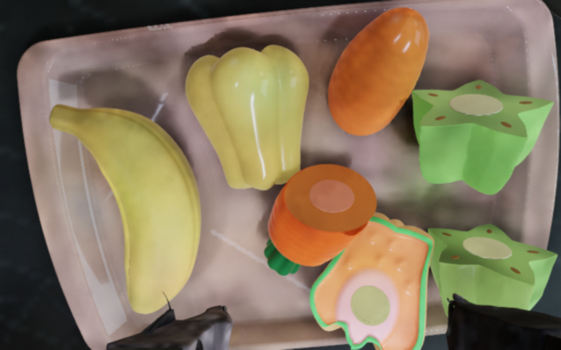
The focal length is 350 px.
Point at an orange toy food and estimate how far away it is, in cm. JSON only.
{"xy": [331, 208], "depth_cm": 13.3}
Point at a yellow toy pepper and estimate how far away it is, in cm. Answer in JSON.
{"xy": [248, 122], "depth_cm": 12.9}
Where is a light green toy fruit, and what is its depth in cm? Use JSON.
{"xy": [480, 132], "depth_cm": 11.7}
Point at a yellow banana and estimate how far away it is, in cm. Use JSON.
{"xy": [161, 192], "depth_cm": 13.0}
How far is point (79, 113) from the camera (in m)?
0.129
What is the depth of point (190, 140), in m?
0.156
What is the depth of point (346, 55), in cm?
13.0
